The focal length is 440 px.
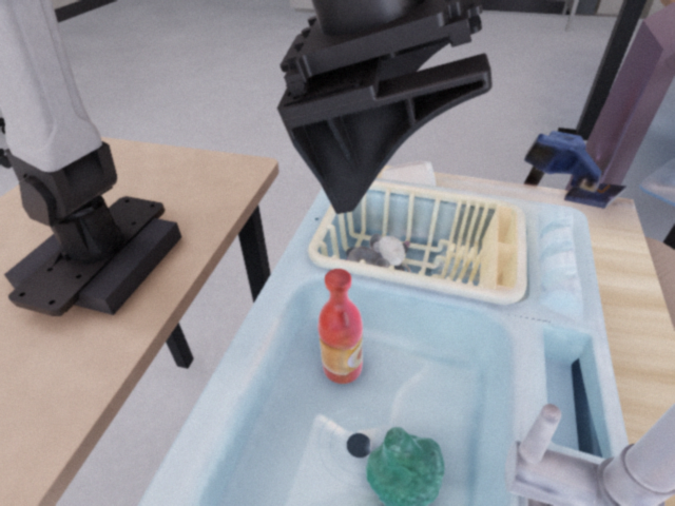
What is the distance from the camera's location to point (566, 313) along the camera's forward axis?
0.335 m

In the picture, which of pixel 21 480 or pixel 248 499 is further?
pixel 21 480

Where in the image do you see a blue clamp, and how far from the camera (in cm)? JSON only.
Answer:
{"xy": [563, 148], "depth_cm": 54.9}

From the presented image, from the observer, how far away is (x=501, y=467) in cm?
26.7

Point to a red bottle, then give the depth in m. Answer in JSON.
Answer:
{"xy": [340, 364], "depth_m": 0.335}

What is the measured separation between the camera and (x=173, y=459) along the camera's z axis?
26.2 centimetres

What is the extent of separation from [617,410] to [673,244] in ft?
3.157

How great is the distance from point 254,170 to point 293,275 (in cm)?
38.5

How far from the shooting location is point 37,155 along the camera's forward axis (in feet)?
1.301

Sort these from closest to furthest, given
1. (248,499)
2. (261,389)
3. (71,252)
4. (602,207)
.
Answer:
(248,499) → (261,389) → (71,252) → (602,207)

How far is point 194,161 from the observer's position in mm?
738

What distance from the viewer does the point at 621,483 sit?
188 mm

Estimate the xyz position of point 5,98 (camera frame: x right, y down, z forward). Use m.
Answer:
(-0.284, -0.132, 0.377)

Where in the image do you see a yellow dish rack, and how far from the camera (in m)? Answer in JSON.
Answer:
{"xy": [505, 267], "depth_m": 0.412}

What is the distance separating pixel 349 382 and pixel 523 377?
132mm

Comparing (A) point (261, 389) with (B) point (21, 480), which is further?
(B) point (21, 480)

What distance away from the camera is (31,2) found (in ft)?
1.072

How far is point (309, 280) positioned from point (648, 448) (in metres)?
0.252

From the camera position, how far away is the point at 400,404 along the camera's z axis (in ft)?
1.131

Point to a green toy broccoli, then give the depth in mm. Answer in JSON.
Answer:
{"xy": [409, 471], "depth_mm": 269}

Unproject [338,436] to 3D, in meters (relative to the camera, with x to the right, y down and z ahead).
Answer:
(0.000, 0.138, 0.329)
